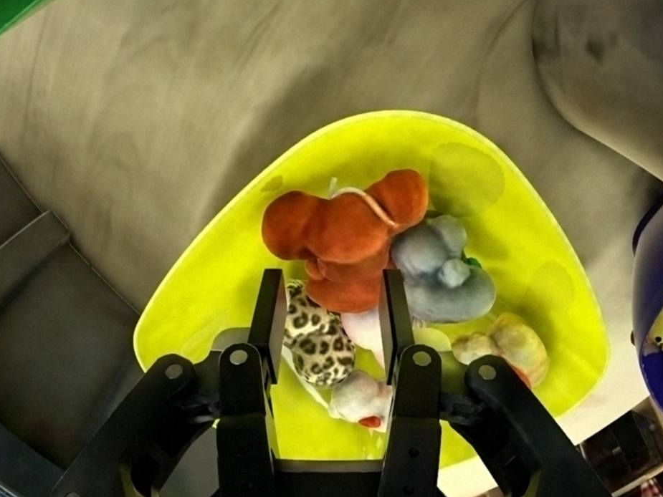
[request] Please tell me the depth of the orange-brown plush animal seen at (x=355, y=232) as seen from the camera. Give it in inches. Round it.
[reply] 5 inches.
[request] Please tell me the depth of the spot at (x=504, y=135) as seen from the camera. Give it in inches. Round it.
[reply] 6 inches.
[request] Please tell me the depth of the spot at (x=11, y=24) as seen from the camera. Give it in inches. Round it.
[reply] 3 inches.
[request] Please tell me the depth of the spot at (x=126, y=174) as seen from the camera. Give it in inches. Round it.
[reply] 8 inches.
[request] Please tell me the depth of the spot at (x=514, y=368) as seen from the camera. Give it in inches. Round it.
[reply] 6 inches.
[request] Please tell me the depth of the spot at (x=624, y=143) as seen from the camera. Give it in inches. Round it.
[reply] 4 inches.
